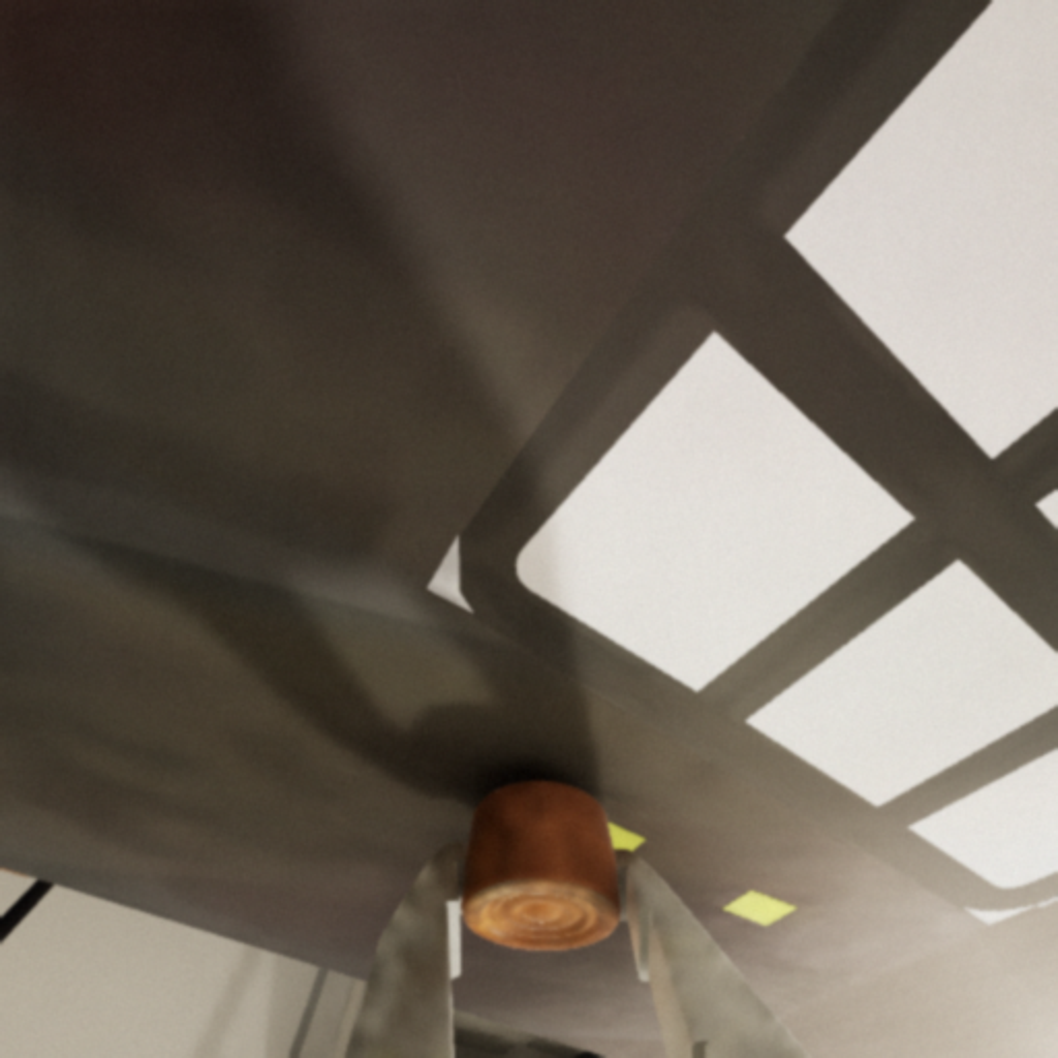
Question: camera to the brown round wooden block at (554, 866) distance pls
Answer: 7.2 centimeters.

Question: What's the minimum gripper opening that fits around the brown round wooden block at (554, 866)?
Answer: 3.0 centimeters.

